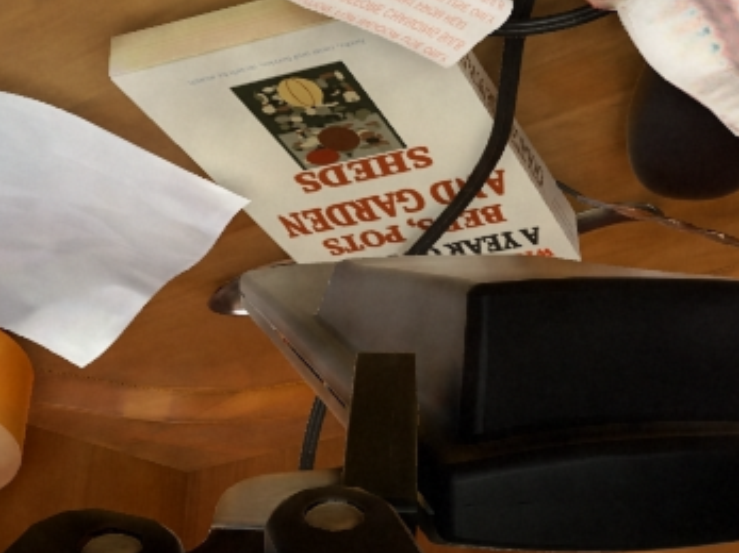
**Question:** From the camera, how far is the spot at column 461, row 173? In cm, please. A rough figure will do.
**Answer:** Roughly 48 centimeters.

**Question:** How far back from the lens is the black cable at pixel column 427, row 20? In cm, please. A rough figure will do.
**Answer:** Roughly 39 centimeters.

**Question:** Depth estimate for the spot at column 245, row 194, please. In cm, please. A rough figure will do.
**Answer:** Roughly 49 centimeters.

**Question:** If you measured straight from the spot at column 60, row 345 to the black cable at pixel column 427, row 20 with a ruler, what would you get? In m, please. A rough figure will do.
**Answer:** Roughly 0.32 meters.

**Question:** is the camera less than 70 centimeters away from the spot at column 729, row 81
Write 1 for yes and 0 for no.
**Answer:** 1

